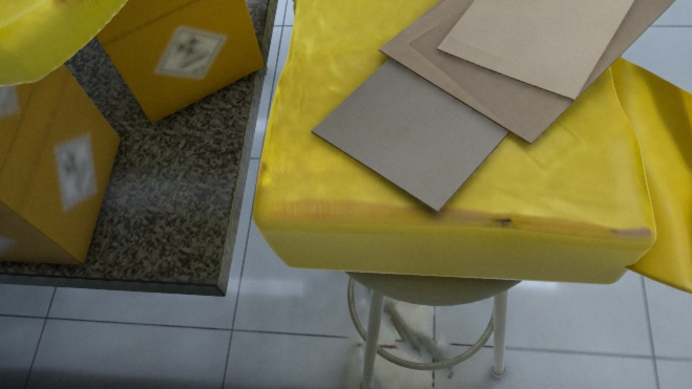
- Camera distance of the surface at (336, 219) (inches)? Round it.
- 23 in from the camera.
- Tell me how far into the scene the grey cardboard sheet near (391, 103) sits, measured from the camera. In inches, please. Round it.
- About 25 in from the camera.
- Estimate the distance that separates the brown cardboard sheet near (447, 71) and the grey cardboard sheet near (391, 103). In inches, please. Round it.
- I'd say 3 in.
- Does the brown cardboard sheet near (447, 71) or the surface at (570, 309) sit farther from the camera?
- The surface at (570, 309).
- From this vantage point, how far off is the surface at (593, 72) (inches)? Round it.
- Maybe 25 in.
